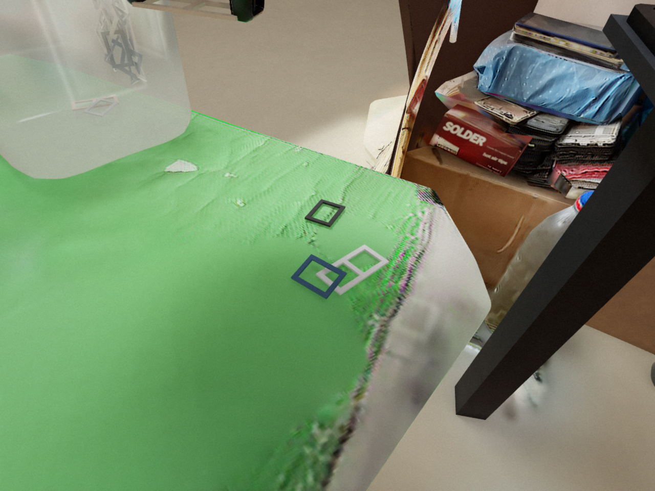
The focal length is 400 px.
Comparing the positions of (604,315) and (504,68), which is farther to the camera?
(604,315)

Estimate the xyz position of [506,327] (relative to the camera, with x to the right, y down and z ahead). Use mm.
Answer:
(208, 95, 467)

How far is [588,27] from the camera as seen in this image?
23.93 inches

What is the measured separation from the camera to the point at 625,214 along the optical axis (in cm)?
28.6

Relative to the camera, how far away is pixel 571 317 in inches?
15.16

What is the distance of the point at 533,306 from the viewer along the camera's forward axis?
0.406 m

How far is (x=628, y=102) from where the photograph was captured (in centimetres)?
60.1

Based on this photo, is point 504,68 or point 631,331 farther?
point 631,331

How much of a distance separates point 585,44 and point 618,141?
149 millimetres

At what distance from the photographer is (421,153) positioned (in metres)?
0.671

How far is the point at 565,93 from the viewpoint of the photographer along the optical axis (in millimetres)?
587

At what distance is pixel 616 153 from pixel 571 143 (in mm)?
56

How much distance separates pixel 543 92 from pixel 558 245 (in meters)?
0.338

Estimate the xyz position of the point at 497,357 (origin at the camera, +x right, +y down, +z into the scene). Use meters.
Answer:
(0.203, 0.135, 0.481)

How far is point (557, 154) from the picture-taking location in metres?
0.589

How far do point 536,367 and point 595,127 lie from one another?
0.357 m
